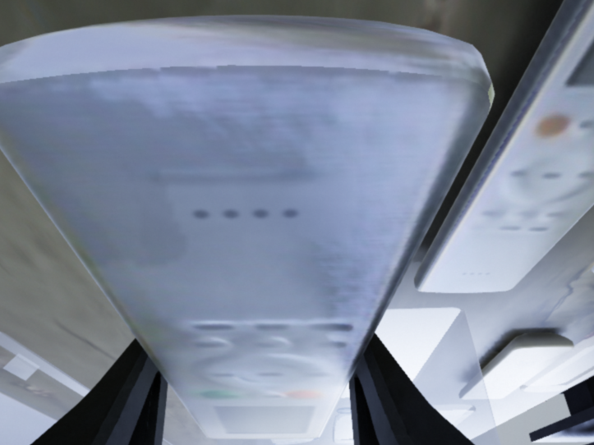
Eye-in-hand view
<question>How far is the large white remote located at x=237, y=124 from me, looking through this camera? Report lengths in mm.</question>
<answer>roughly 47 millimetres</answer>
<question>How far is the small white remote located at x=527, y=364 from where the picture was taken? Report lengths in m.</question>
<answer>roughly 0.365 metres</answer>
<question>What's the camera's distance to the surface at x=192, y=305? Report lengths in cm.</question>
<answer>roughly 8.2 centimetres</answer>
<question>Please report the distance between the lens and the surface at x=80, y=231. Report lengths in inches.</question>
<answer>roughly 2.4 inches</answer>
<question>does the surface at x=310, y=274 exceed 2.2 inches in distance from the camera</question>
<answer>yes</answer>
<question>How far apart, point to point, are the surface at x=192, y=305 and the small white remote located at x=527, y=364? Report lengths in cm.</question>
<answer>roughly 35.8 centimetres</answer>
